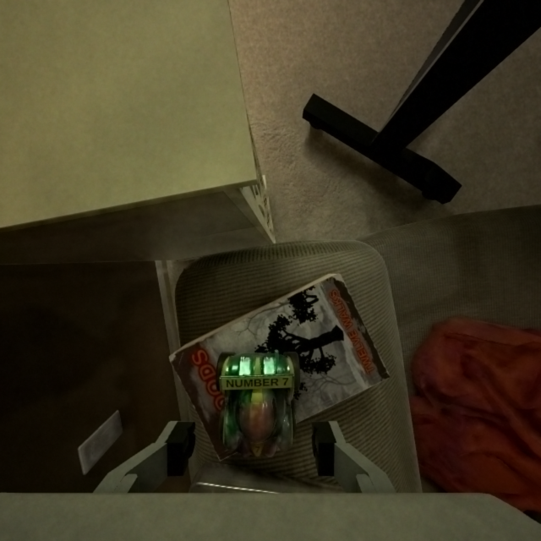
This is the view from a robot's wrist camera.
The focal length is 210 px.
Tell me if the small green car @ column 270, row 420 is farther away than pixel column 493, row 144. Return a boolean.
false
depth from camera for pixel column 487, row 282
Around 0.449 metres.
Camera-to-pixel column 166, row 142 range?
That's 0.141 metres.
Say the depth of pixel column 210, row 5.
About 0.134 metres from the camera.
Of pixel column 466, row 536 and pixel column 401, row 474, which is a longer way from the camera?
Pixel column 401, row 474 is further.
